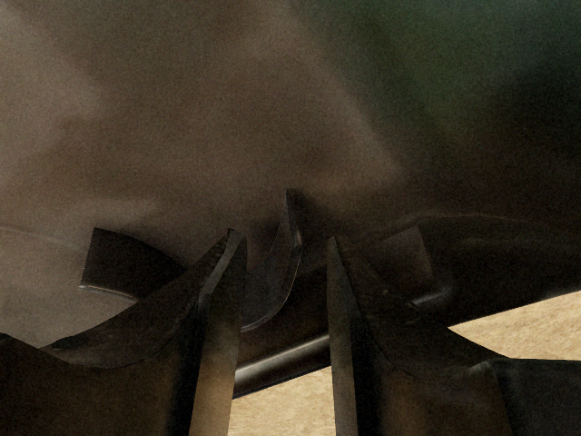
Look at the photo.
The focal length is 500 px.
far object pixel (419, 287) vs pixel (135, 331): Pixel (419, 287)
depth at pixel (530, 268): 0.13 m
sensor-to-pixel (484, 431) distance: 0.03 m
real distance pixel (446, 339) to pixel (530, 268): 0.06 m
